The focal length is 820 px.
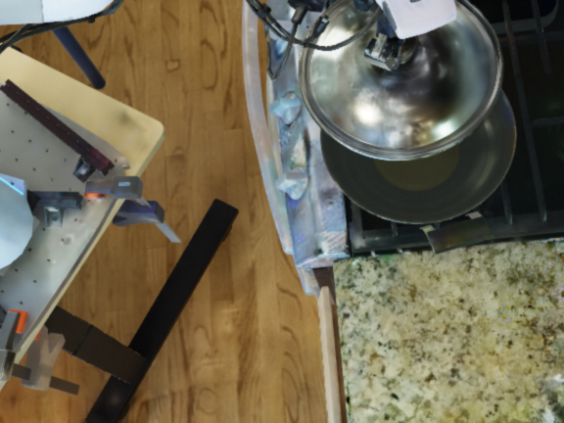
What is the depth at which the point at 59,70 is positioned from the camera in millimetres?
2453

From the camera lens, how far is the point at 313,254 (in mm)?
1191

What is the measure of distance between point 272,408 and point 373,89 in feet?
3.932

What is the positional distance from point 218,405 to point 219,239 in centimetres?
41.9

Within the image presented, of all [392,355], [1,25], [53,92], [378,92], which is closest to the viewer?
[378,92]

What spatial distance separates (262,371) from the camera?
2.081 meters

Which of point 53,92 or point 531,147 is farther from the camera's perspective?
point 53,92

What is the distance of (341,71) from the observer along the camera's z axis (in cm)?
107.0

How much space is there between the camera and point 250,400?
2.062 metres

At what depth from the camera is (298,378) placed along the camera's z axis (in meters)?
2.064

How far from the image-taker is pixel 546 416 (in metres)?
1.086

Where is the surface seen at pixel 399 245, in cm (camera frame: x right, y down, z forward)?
(16.7, 4.8, 116.4)

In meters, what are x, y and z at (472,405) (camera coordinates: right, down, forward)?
(0.255, 0.260, 1.103)

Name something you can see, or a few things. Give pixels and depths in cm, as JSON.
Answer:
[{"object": "stove knob", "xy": [292, 102], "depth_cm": 126.0}, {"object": "oven door handle", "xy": [275, 202], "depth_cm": 130.7}]

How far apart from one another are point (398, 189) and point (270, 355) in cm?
102.0

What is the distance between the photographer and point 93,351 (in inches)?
67.90

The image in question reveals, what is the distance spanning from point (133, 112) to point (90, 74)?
0.325 ft

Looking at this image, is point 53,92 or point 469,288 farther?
point 53,92
